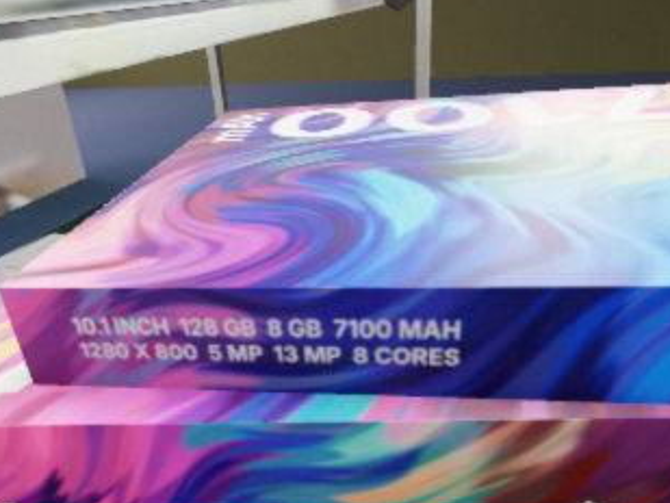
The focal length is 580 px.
Looking at the surface at (384, 217) and the surface at (506, 285), the one further back is the surface at (384, 217).
The depth of the surface at (33, 347) is 173 millimeters.
Measured from the camera, the closer of the surface at (495, 276) and the surface at (126, 44) is the surface at (495, 276).
The surface at (40, 430) sits 162 millimeters from the camera.
The surface at (250, 267) sits 168 millimeters from the camera.
The 3D distance between the surface at (126, 44) and the surface at (506, 285) comes to 353 millimeters.
